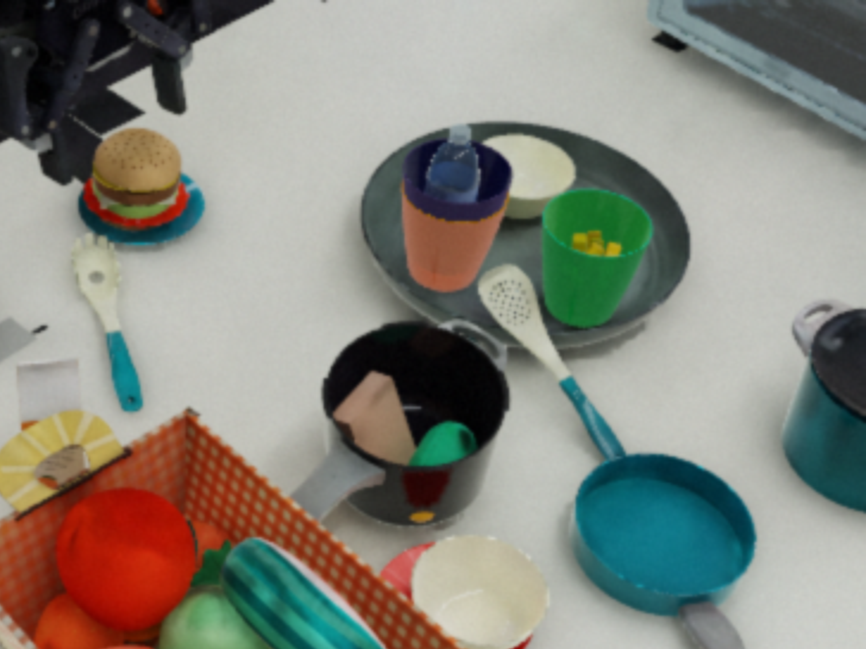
(1) Would you mind estimating how wide the toy burger at (x=132, y=160) is?
Solution: Approximately 70 mm.
(2) Estimate the distance that separates the toy burger at (x=132, y=160) and the red toy tomato at (x=124, y=564).
Solution: ~406 mm
(3) Give me the depth of the toy burger at (x=132, y=160).
Solution: It's about 1170 mm away.
(4) Work out how far the toy watermelon slice at (x=296, y=626) is from the green plastic cup at (x=579, y=281).
Solution: Best guess: 381 mm.
(5) Edge to edge, how wide is the red toy tomato at (x=124, y=564)?
Solution: Around 79 mm across.
(6) Compare the depth of the green plastic cup at (x=579, y=281) and the red toy tomato at (x=124, y=564); which is closer to the camera?
Solution: the red toy tomato
